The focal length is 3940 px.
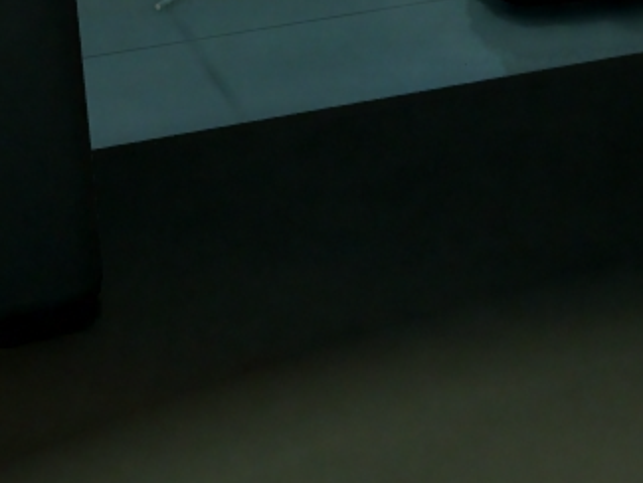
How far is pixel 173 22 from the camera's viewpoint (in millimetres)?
3136

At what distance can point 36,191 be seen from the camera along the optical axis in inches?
102.13

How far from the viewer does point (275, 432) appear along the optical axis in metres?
2.517

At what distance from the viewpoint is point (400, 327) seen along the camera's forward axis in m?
2.634

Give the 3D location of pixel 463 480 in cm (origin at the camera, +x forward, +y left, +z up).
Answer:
(244.6, -8.8, -14.8)

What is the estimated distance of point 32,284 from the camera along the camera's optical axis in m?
2.621

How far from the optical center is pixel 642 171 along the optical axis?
2827mm

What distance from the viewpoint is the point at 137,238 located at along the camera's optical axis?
109.52 inches

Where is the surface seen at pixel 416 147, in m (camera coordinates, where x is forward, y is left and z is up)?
(2.888, -0.070, 0.069)

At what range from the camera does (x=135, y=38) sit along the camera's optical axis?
3113mm

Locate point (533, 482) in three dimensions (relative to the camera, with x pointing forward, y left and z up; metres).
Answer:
(2.438, -0.131, -0.149)

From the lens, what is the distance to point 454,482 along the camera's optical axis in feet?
8.021
